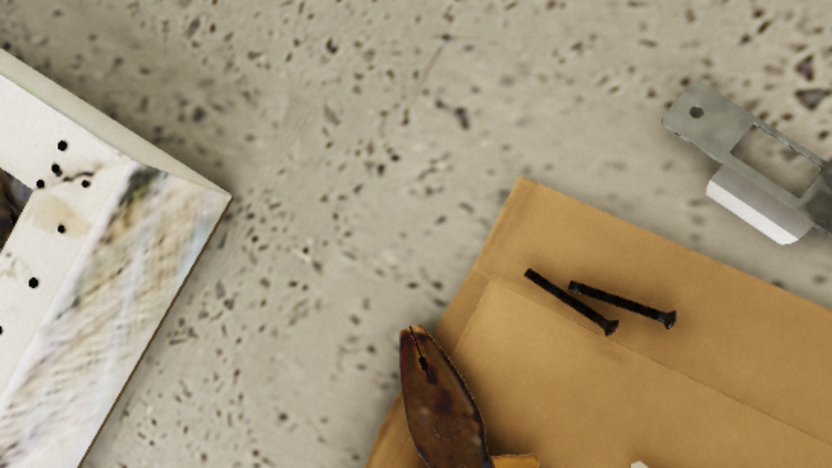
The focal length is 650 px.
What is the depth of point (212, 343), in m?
0.278
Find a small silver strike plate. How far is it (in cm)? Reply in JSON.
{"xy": [768, 214], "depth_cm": 22.0}
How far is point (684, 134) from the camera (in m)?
0.226
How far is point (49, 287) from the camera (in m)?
0.203
